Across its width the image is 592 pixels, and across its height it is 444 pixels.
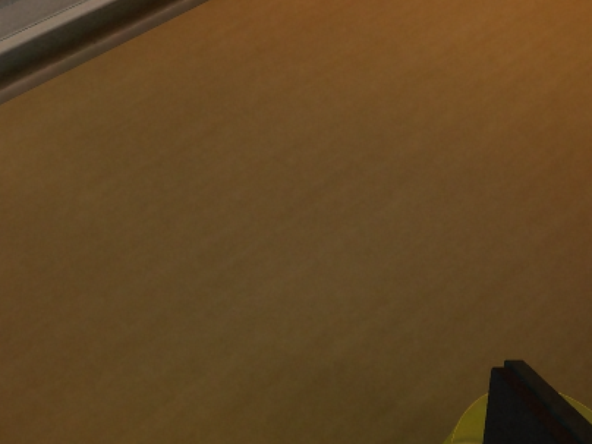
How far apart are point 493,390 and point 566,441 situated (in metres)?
0.02

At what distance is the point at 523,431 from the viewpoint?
3.98 inches

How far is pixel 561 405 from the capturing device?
100 millimetres

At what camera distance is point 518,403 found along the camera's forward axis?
103 millimetres

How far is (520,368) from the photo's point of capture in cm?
11.0

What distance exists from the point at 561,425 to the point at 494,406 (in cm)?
1.7

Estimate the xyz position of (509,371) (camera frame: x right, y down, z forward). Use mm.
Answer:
(38, 27, 110)

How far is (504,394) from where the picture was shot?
4.22 inches

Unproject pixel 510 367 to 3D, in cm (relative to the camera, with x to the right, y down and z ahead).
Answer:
(3.9, 2.7, 11.2)

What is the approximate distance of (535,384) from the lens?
0.10 metres

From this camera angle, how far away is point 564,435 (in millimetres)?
93

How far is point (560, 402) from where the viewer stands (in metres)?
0.10

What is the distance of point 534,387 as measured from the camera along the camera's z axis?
104 millimetres

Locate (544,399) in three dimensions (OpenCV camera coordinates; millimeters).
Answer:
(41, 29, 101)
